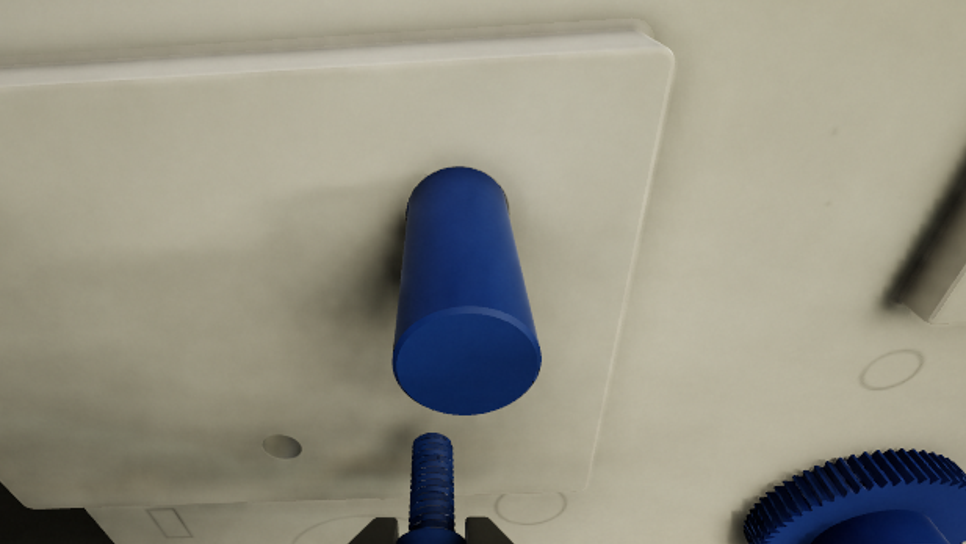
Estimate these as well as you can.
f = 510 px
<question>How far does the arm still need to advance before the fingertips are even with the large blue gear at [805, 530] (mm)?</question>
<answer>50 mm in the pointing direction.</answer>
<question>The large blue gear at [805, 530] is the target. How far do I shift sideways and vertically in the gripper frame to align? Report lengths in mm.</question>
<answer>Go 108 mm right and 45 mm down.</answer>
